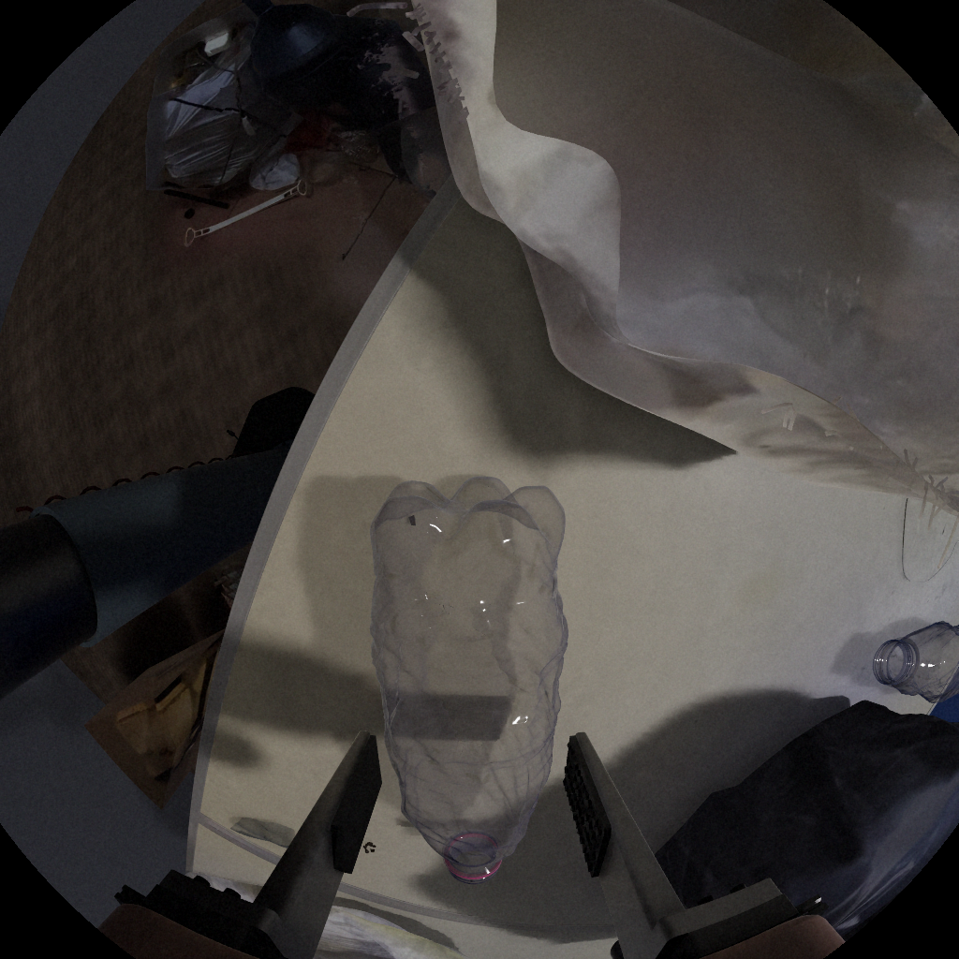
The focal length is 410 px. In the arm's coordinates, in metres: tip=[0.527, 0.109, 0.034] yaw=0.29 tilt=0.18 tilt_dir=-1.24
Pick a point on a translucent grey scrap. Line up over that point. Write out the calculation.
Translucent grey scrap: pixel (276, 833)
Spot straight below the gripper: (472, 711)
Gap right in the picture ≈ -0.129 m
Gap up in the picture ≈ -0.133 m
Picture right, in the arm's axes = (cos(yaw), sin(yaw)) = (cos(0.29), sin(0.29)) = (0.958, 0.286)
Picture up, in the arm's axes = (-sin(yaw), cos(yaw)) = (-0.286, 0.958)
Move = gap right * picture right + gap up * picture up = -0.129 * (0.958, 0.286) + (-0.133) * (-0.286, 0.958) = (-0.086, -0.164) m
Target = tip + move = (0.527, 0.109) + (-0.086, -0.164) = (0.441, -0.055) m
Length of the move = sqrt((-0.086)^2 + (-0.164)^2) = 0.185 m
Already lined up (within 0.02 m)? 0.185 >= 0.02, so no
